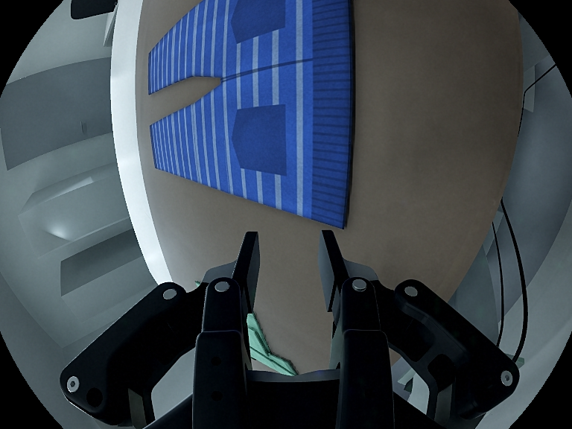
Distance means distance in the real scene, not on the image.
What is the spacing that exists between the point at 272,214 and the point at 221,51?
204 mm

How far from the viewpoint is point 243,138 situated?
0.213m

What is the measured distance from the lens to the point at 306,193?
187 millimetres

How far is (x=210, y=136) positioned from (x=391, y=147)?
8.54 inches

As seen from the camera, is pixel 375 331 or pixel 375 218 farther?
pixel 375 218

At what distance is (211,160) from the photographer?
268 mm

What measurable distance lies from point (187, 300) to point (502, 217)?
3.292 feet

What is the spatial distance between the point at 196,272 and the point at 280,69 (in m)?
0.492

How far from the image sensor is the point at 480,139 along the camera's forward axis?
3.45 inches

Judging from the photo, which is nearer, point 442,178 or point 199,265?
point 442,178

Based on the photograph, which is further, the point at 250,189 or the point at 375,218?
the point at 250,189

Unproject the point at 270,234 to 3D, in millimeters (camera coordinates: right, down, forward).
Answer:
(-18, 23, 247)

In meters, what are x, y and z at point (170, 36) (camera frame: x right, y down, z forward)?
(-0.207, -0.318, 0.246)

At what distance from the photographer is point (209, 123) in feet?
0.801

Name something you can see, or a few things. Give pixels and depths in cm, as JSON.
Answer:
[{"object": "trousers", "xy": [244, 130], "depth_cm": 20.9}]

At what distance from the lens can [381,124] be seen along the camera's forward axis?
0.129 meters

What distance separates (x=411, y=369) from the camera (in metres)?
0.317

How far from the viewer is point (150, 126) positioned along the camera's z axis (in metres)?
0.399
